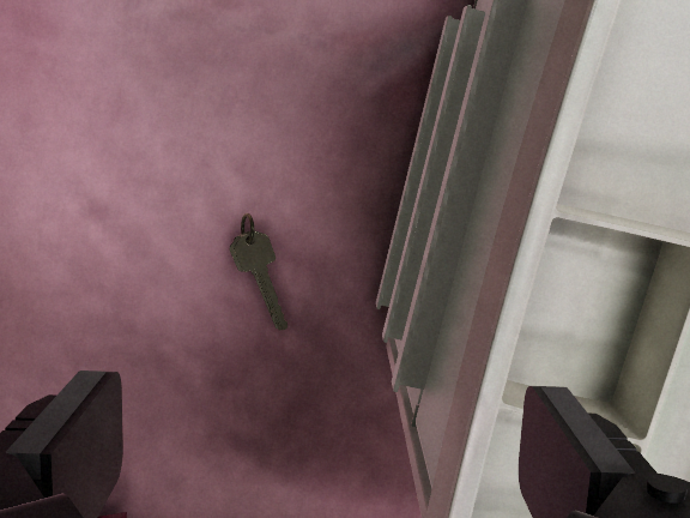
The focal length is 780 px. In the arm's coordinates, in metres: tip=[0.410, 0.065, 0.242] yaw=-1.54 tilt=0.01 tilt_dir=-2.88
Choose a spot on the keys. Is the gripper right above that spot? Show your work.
Keys: at (243, 251)
Going straight down, the gripper lands at: (327, 201)
Offset right in the picture ≈ -0.045 m
Offset up in the picture ≈ -0.028 m
Picture right, in the arm's axes = (cos(yaw), sin(yaw)) = (cos(-1.54), sin(-1.54)) = (0.031, -1.000)
Picture up, in the arm's axes = (-sin(yaw), cos(yaw)) = (1.000, 0.031)
Move = offset right × picture right + offset up × picture up = -0.045 × (0.031, -1.000) + (-0.028) × (1.000, 0.031) = (-0.029, 0.044) m
New position = tip + move = (0.410, 0.065) + (-0.029, 0.044) = (0.381, 0.109) m
Length of the move = √((-0.029)² + 0.044²) = 0.053 m
Lined up (within 0.02 m)? 0.053 ≥ 0.02, so no
